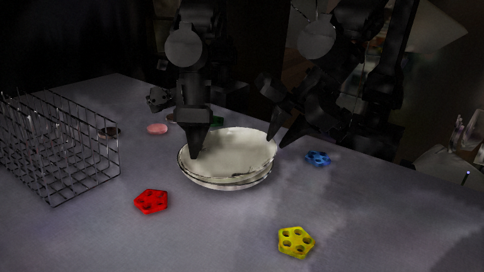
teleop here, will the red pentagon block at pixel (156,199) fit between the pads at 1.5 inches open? no
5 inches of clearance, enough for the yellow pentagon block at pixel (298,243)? yes
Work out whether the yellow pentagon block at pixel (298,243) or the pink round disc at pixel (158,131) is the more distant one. the pink round disc
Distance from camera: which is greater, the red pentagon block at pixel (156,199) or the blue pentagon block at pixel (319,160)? the blue pentagon block
